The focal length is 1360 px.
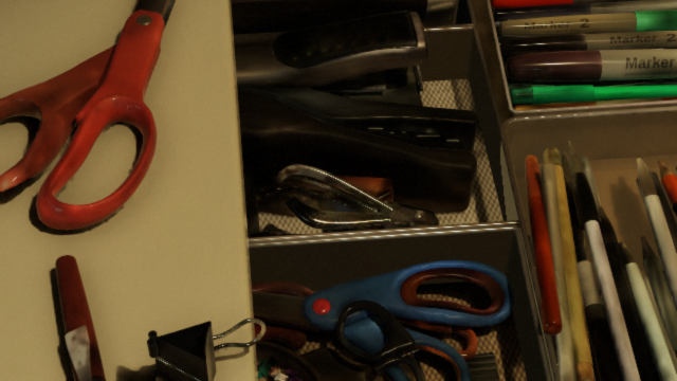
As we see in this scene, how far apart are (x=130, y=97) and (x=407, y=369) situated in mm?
230

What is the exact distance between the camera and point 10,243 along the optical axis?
1.729 feet

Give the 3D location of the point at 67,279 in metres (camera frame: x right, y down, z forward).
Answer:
(-0.100, 0.033, 0.503)

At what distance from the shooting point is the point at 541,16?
0.85 metres

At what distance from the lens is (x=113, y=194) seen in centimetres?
52.4

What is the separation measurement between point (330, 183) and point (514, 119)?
0.369 feet

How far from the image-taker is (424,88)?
33.69 inches

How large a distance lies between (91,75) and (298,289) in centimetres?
21.4

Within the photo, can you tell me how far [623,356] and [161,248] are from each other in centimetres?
27.1

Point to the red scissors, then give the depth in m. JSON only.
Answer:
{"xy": [113, 76], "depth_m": 0.568}

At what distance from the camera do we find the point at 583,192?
0.75 metres

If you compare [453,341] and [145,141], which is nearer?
[145,141]

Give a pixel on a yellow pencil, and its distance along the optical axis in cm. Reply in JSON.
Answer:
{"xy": [582, 332], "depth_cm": 69.5}

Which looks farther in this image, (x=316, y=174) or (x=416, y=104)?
(x=416, y=104)

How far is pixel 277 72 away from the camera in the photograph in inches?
30.94

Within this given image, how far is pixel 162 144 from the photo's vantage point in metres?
0.56

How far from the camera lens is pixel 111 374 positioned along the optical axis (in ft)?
1.61

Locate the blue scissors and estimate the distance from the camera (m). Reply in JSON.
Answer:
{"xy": [321, 304], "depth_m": 0.718}

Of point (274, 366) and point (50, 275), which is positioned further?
point (274, 366)

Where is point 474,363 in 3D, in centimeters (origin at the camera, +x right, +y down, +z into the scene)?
(7.2, 9.1, 71.9)

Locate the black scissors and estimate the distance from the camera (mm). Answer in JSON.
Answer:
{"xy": [398, 336], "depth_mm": 705}

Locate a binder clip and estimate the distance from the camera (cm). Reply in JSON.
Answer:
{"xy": [171, 359], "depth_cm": 46.8}
